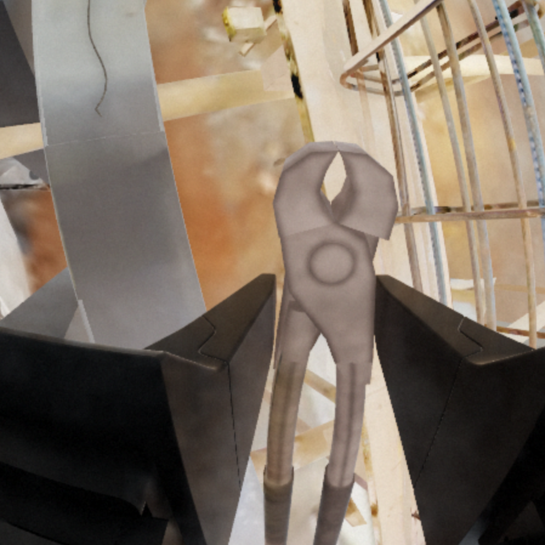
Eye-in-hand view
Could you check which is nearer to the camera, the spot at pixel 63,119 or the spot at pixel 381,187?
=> the spot at pixel 381,187
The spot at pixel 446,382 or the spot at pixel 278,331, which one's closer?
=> the spot at pixel 446,382
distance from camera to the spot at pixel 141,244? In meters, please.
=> 0.268 metres
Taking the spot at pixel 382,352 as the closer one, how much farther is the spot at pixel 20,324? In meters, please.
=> 0.445 metres
